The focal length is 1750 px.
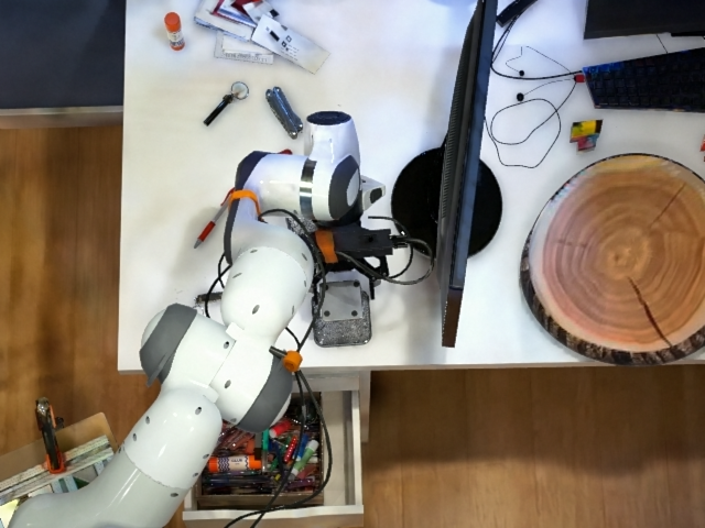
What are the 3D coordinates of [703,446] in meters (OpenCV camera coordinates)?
(0.728, 0.378, 3.642)

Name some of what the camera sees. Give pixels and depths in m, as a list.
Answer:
- black monitor (467, 193): 2.571 m
- paper slip (231, 44): 3.104 m
- wood slice (600, 286): 2.901 m
- black keyboard (657, 81): 3.073 m

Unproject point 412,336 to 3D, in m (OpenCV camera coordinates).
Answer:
(0.101, 0.121, 2.950)

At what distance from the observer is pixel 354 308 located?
285.0 cm

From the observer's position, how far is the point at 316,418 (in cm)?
326.3

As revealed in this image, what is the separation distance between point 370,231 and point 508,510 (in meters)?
1.09

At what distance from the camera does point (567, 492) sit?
361.2 centimetres

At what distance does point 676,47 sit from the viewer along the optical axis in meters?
3.11

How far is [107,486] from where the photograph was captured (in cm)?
231.9

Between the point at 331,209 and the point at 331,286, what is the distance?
0.28m

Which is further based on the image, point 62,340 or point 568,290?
point 62,340

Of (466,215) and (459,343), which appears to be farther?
(459,343)

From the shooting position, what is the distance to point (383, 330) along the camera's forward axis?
9.688 ft

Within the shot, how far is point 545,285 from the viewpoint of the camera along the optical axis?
9.534 ft

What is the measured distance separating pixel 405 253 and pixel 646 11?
0.58 meters

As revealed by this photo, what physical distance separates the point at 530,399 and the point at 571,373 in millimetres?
104

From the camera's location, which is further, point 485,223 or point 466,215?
point 485,223

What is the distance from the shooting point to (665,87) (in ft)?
10.05
